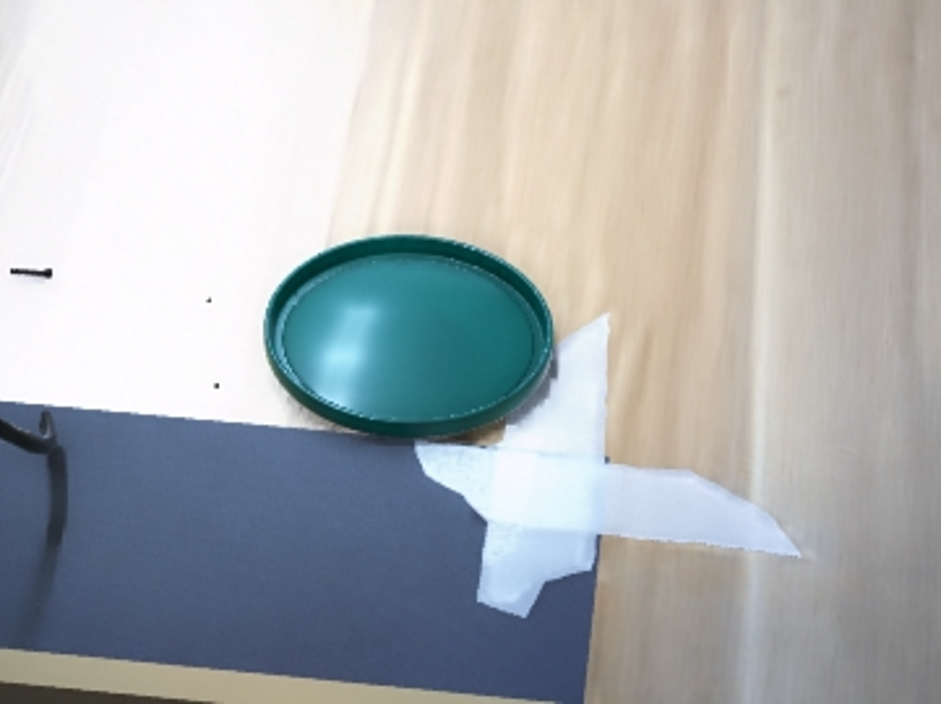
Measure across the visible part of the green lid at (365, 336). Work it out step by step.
Actual size ≈ 8.9 cm
Opposite edges: (263, 336), (552, 336)
Size in the image = 552 - 263 = 289 px
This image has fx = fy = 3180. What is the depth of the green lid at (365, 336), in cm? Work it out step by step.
Depth = focal length · actual size / size in the image = 3180 · 8.9 / 289 = 97.9 cm
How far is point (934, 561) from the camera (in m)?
0.916
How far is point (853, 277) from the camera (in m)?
1.012
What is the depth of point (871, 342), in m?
0.988
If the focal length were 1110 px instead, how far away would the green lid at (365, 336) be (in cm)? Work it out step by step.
Depth = focal length · actual size / size in the image = 1110 · 8.9 / 289 = 34.2 cm
